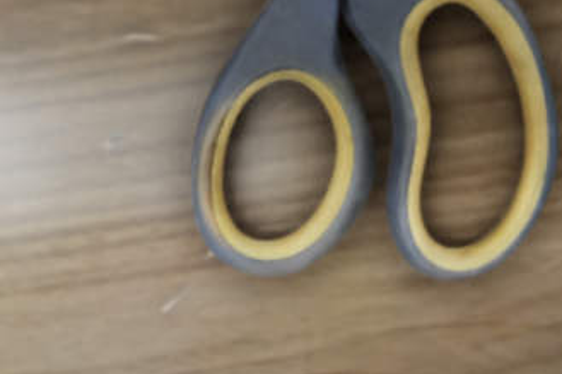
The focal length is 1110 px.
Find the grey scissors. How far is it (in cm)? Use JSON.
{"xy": [381, 14], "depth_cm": 24.0}
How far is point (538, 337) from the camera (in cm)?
28.3
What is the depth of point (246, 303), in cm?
27.6
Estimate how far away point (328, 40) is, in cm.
24.2
